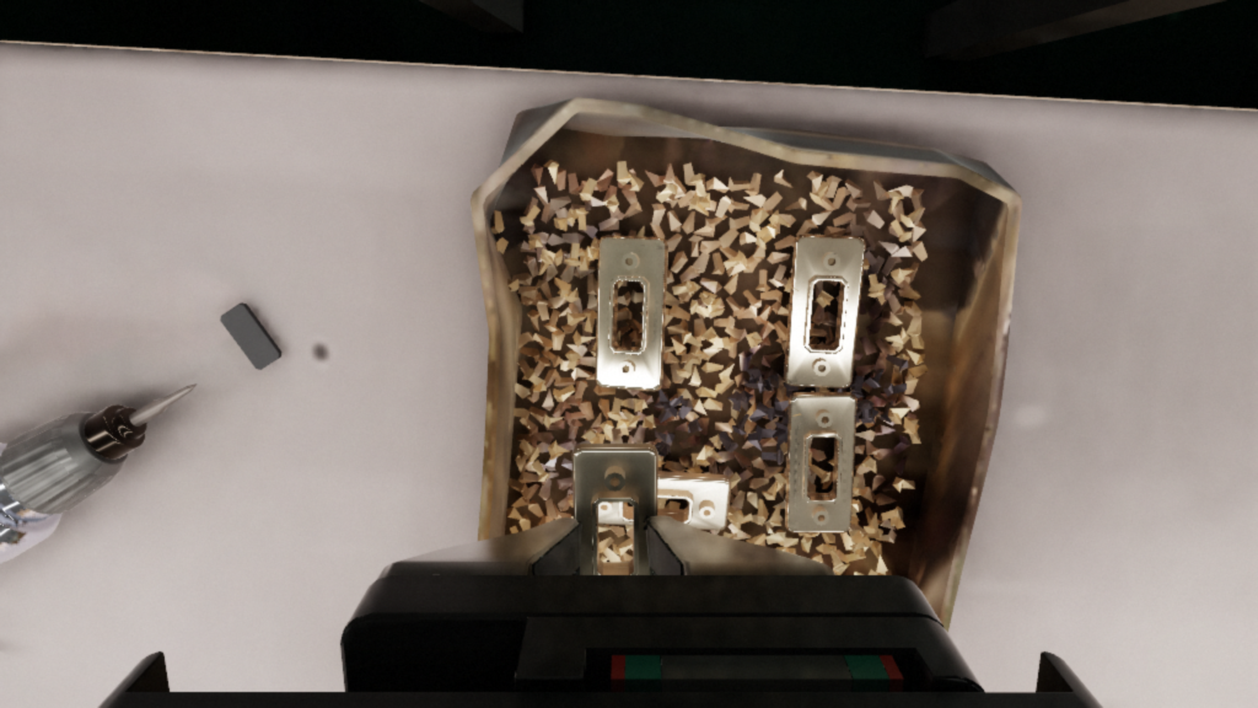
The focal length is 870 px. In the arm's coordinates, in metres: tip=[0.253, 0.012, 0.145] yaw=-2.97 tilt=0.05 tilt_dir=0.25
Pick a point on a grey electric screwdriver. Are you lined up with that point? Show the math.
Grey electric screwdriver: at (59, 478)
Where the gripper would land: (627, 456)
Gap right in the picture ~ -0.148 m
Gap up in the picture ~ -0.003 m
Picture right, in the arm's axes = (cos(yaw), sin(yaw)) = (cos(-2.97), sin(-2.97)) = (-0.985, -0.171)
Picture up, in the arm's axes = (-sin(yaw), cos(yaw)) = (0.171, -0.985)
Move = gap right * picture right + gap up * picture up = -0.148 * (-0.985, -0.171) + (-0.003) * (0.171, -0.985) = (0.145, 0.028) m
Target = tip + move = (0.253, 0.012) + (0.145, 0.028) = (0.398, 0.040) m
Length of the move = sqrt(0.145**2 + 0.028**2) = 0.148 m
Lined up (within 0.02 m)? 0.148 >= 0.02, so no
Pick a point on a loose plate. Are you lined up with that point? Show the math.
Loose plate: at (839, 359)
Where the gripper would land: (627, 456)
Gap right in the picture ~ 0.054 m
Gap up in the picture ~ 0.028 m
Picture right, in the arm's axes = (cos(yaw), sin(yaw)) = (cos(-2.97), sin(-2.97)) = (-0.985, -0.171)
Picture up, in the arm's axes = (-sin(yaw), cos(yaw)) = (0.171, -0.985)
Move = gap right * picture right + gap up * picture up = 0.054 * (-0.985, -0.171) + 0.028 * (0.171, -0.985) = (-0.048, -0.037) m
Target = tip + move = (0.253, 0.012) + (-0.048, -0.037) = (0.205, -0.025) m
Length of the move = sqrt((-0.048)**2 + (-0.037)**2) = 0.061 m
Lined up (within 0.02 m)? 0.061 >= 0.02, so no
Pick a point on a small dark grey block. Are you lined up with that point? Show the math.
Small dark grey block: at (259, 355)
Where the gripper would land: (627, 456)
Gap right in the picture ~ -0.102 m
Gap up in the picture ~ 0.025 m
Picture right, in the arm's axes = (cos(yaw), sin(yaw)) = (cos(-2.97), sin(-2.97)) = (-0.985, -0.171)
Picture up, in the arm's axes = (-sin(yaw), cos(yaw)) = (0.171, -0.985)
Move = gap right * picture right + gap up * picture up = -0.102 * (-0.985, -0.171) + 0.025 * (0.171, -0.985) = (0.105, -0.007) m
Target = tip + move = (0.253, 0.012) + (0.105, -0.007) = (0.358, 0.005) m
Length of the move = sqrt(0.105**2 + (-0.007)**2) = 0.105 m
Lined up (within 0.02 m)? 0.105 >= 0.02, so no
